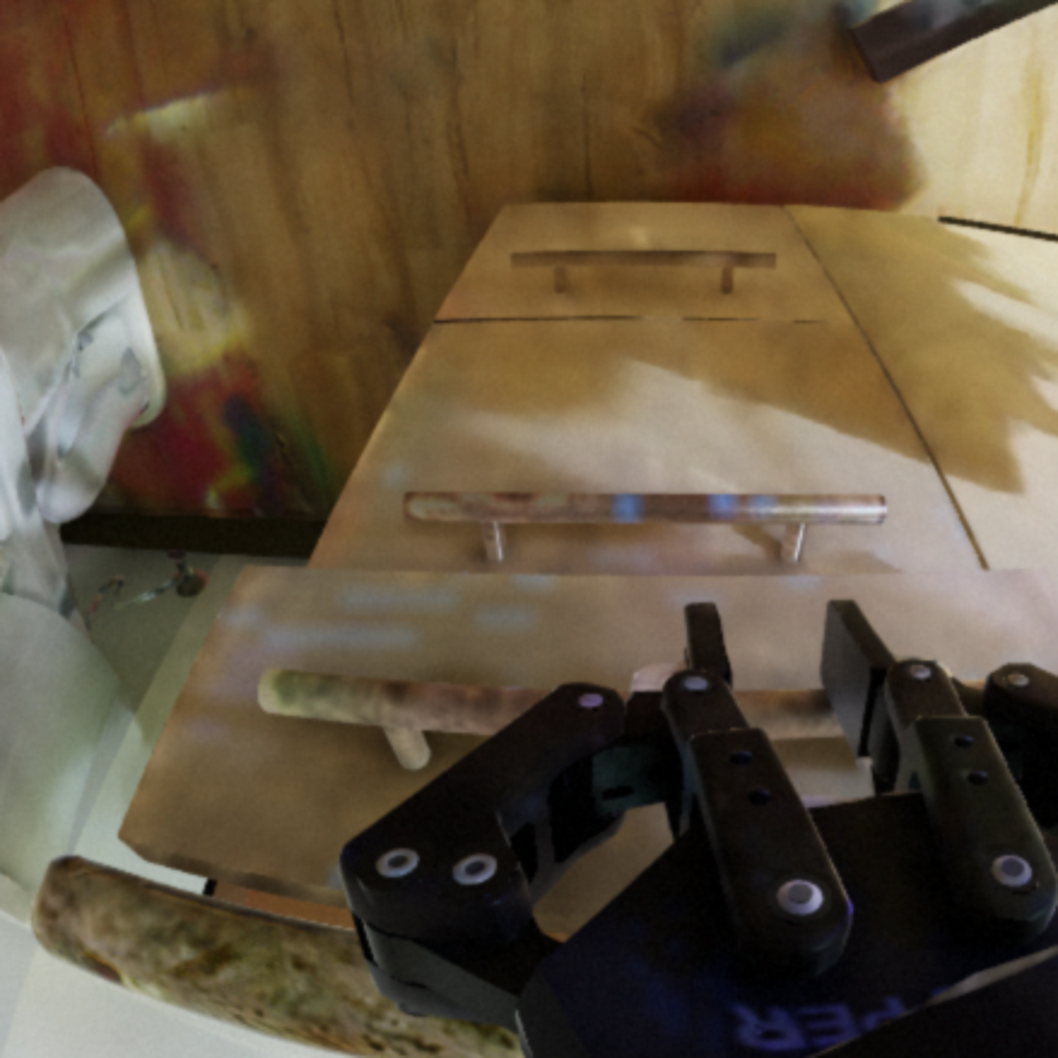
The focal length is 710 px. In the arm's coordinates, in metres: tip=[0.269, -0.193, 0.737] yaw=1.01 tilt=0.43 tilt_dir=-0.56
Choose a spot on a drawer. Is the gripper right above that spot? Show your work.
Drawer: at (632, 256)
Where the gripper would land: (667, 119)
Gap right in the picture ≈ -0.038 m
Gap up in the picture ≈ -0.047 m
Picture right, in the arm's axes = (cos(yaw), sin(yaw)) = (cos(1.01), sin(1.01)) = (0.532, 0.847)
Picture up, in the arm's axes = (-sin(yaw), cos(yaw)) = (-0.847, 0.532)
Move = gap right * picture right + gap up * picture up = -0.038 * (0.532, 0.847) + (-0.047) * (-0.847, 0.532) = (0.020, -0.057) m
Target = tip + move = (0.269, -0.193) + (0.020, -0.057) = (0.289, -0.250) m
Length of the move = sqrt(0.020^2 + (-0.057)^2) = 0.060 m
Lined up (within 0.02 m)? 0.060 >= 0.02, so no
